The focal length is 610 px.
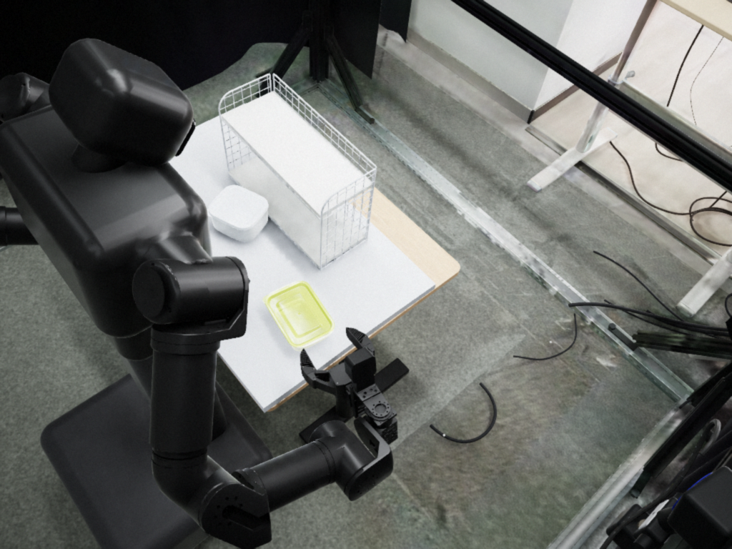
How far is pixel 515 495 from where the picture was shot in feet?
5.991

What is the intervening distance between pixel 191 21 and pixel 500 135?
4.456 ft

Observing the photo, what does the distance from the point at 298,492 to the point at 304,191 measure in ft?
2.112

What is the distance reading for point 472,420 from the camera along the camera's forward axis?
195.1 cm

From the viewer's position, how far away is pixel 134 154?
0.820m

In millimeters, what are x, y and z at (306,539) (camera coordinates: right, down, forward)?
(-167, 742, 1721)

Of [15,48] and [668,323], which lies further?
[668,323]

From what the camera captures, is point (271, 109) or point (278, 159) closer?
point (278, 159)

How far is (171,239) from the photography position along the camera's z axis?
0.827 m

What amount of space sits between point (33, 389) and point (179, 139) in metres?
1.431

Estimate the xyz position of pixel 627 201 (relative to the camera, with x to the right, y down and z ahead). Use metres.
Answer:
(1.081, -0.299, 2.533)

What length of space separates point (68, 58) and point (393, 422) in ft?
2.462

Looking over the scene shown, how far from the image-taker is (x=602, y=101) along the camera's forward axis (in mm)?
1670

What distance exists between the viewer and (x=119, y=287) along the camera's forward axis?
0.837 meters

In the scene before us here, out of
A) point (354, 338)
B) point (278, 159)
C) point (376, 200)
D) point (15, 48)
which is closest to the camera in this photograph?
point (354, 338)

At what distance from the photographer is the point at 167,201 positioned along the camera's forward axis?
842mm

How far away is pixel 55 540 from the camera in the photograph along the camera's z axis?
1.679 meters
